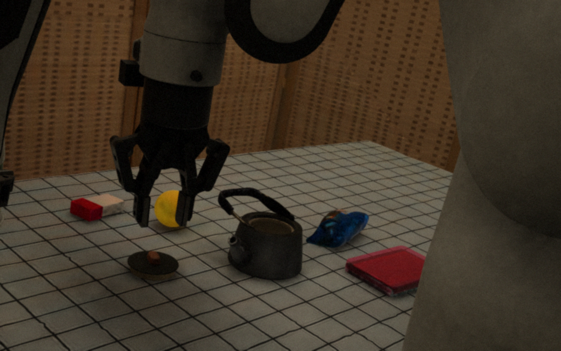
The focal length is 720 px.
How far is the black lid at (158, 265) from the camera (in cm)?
85.2
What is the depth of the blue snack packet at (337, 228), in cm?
105.9
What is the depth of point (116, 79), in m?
1.455
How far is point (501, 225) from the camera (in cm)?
41.2
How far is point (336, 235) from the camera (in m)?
1.008
